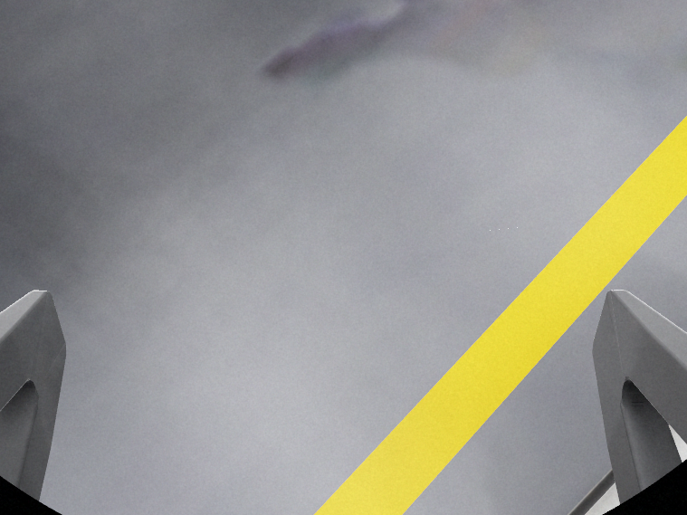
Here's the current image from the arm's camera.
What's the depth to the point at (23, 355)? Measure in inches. 4.8
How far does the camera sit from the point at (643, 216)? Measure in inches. 46.1
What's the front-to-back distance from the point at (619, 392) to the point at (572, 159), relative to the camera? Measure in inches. 42.6
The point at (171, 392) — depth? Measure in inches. 41.4
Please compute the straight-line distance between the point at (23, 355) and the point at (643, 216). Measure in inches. 45.2
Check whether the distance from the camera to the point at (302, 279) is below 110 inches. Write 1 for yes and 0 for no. 1
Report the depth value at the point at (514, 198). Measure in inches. 46.5
